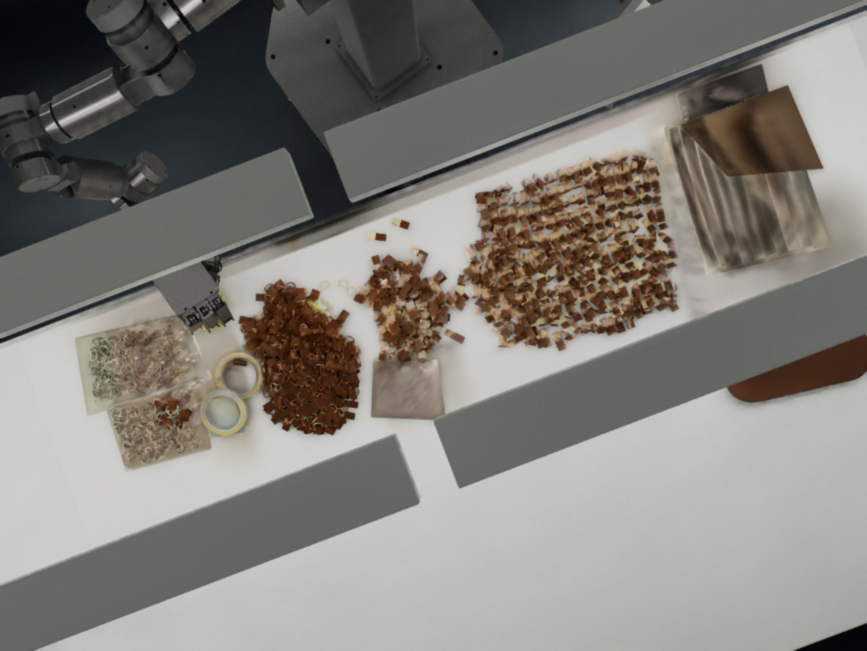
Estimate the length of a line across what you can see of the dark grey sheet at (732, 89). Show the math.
Actual size ≈ 19.0 cm
Edge pixels: (679, 107), (765, 78)
Size in the image = sqrt((765 - 679)^2 + (107 - 78)^2) = 91 px
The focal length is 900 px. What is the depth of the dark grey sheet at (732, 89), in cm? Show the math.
Distance from the camera = focal length * actual size / size in the image = 900 * 19.0 / 91 = 187.9 cm
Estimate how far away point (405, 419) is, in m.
1.909
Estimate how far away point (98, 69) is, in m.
2.682
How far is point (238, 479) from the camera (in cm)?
191.4
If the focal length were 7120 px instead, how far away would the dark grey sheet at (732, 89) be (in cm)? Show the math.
Distance from the camera = focal length * actual size / size in the image = 7120 * 19.0 / 91 = 1486.6 cm
